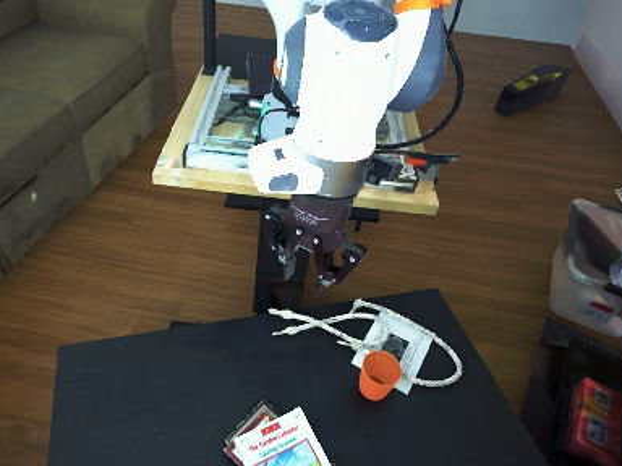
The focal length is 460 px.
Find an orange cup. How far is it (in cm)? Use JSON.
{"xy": [379, 369], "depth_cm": 95.7}
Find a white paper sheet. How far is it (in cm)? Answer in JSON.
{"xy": [412, 343], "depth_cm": 103.9}
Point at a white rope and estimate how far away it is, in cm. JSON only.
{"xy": [349, 338], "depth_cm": 102.3}
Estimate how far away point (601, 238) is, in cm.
183.7
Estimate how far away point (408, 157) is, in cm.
102.1
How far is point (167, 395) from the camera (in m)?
0.926
